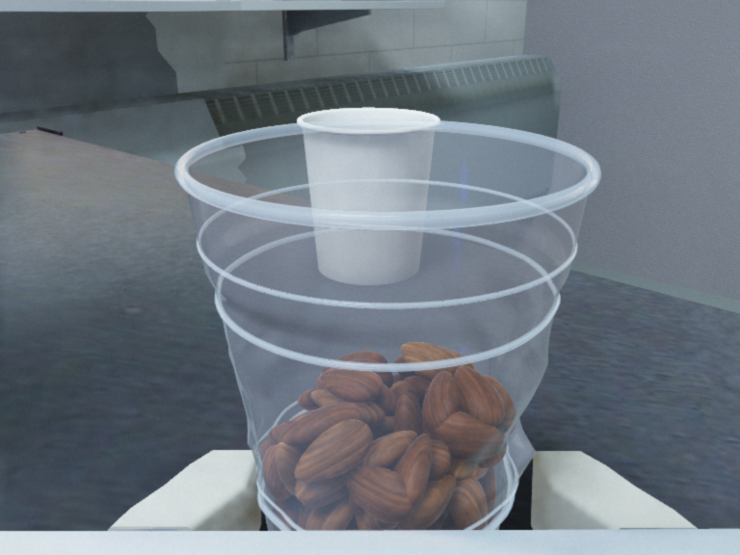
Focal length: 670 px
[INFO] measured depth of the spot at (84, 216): 20.6 inches
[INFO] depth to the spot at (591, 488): 6.7 inches
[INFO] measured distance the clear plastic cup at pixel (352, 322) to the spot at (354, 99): 62.9 inches
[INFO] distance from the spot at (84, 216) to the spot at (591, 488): 18.1 inches
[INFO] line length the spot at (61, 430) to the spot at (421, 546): 7.2 inches
